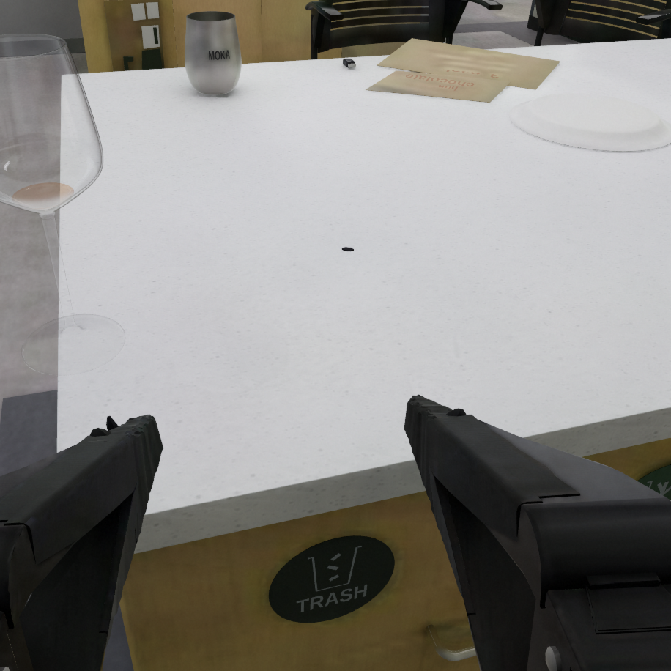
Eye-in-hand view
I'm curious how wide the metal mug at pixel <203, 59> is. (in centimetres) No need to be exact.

Maybe 9 centimetres.

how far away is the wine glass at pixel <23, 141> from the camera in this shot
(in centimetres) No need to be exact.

The camera is 41 centimetres from the wine glass at pixel <23, 141>.

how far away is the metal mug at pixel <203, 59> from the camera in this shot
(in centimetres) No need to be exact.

Roughly 104 centimetres from the viewpoint.

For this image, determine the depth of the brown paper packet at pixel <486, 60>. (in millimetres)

1266 millimetres.

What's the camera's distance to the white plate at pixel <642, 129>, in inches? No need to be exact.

36 inches.

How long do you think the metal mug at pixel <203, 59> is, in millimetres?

Roughly 130 millimetres.

